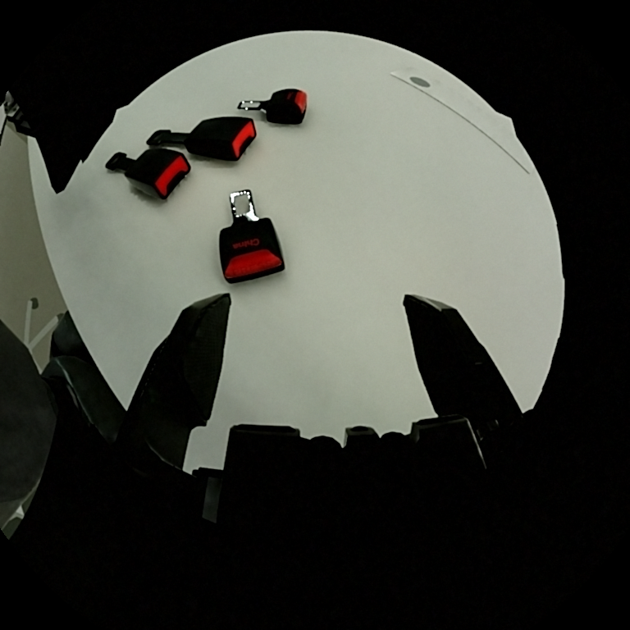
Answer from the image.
> Give an estimate of the distance between the surface at <469, 317> and the black seat belt extender at <240, 254>. Give it in cm. Return JSON.
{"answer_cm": 21.4}
> Give an estimate of the distance between the white rectangular panel at <412, 73> and the surface at <272, 137>. Give it in cm. Return JSON.
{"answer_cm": 33.8}
> Give an estimate of the distance between the surface at <349, 276> and the surface at <409, 53>. Give it in cm. Return JSON.
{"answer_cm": 58.9}
> Give an estimate of the distance between the black seat belt buckle at <168, 167> and the surface at <392, 138>. Give it in cm. Return JSON.
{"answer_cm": 26.3}
> Give an estimate of the distance between the surface at <51, 211> and the surface at <429, 414>. Give it in cm. Return JSON.
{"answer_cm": 55.7}
> Estimate depth: the black seat belt extender at <240, 254>. Give it in cm. Return JSON.
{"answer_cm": 19.2}
> Given the white rectangular panel at <412, 73> and the black seat belt buckle at <168, 167>, return the one closer to the camera. Return JSON.
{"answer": "black seat belt buckle"}
> Is the separation between the surface at <51, 211> and the camera under 10 cm? Return JSON.
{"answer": false}
